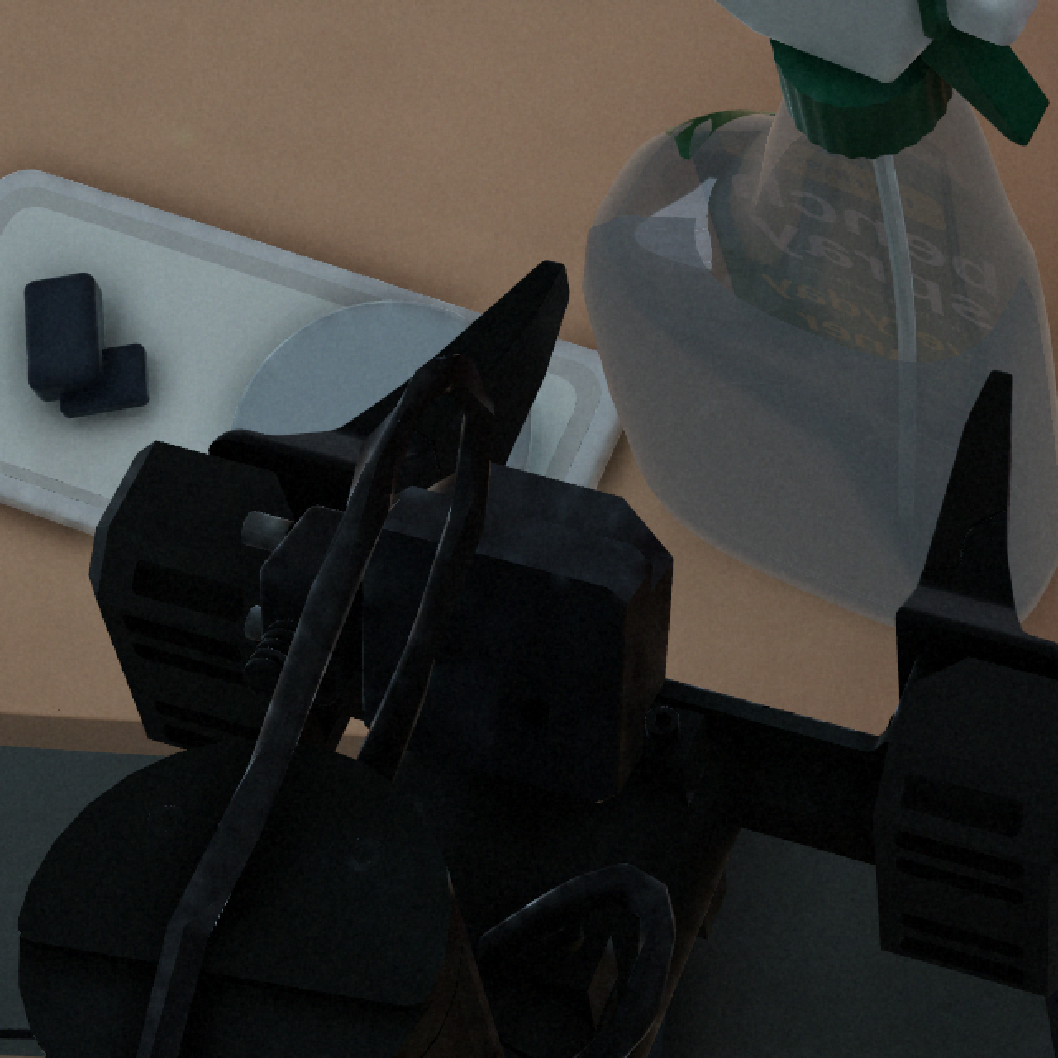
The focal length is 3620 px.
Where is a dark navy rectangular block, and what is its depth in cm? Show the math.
Location: (70, 356)
Edge pixels: (72, 274), (95, 414)
Apparent span = √((95 − 72)² + (414 − 274)²) = 142 px
True span ≈ 3.5 cm
Distance = focal length × true span ÷ apparent span = 3620 × 3.5 ÷ 142 = 89.2 cm
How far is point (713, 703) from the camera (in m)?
0.58
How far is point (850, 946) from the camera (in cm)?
169.3
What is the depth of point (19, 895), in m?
1.76
